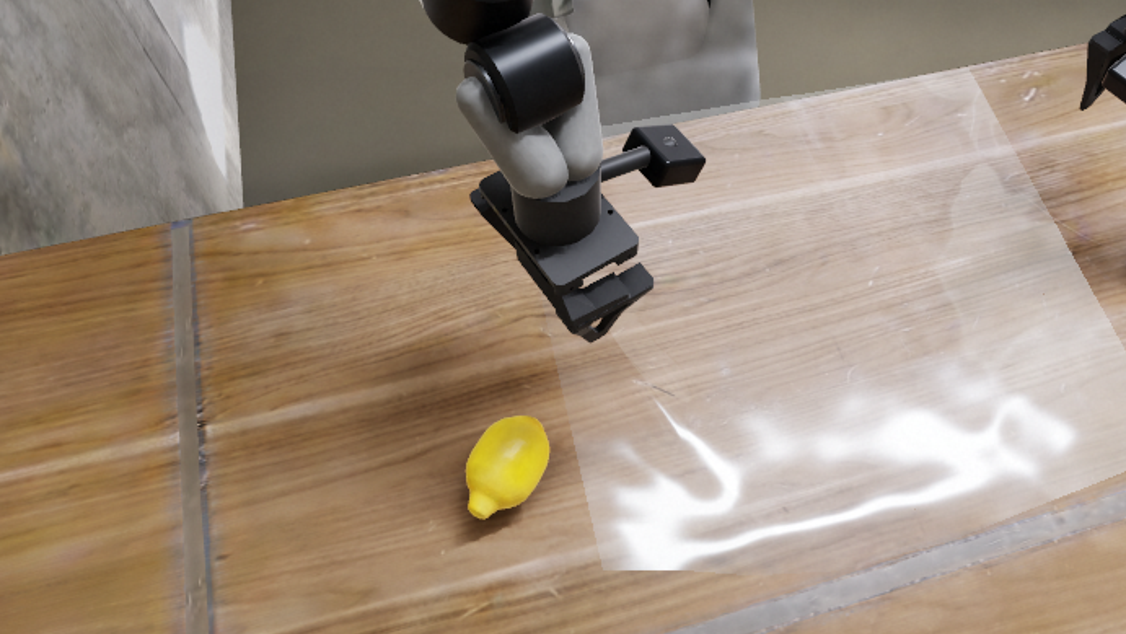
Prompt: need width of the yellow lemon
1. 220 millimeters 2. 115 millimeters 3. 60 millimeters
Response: 3. 60 millimeters

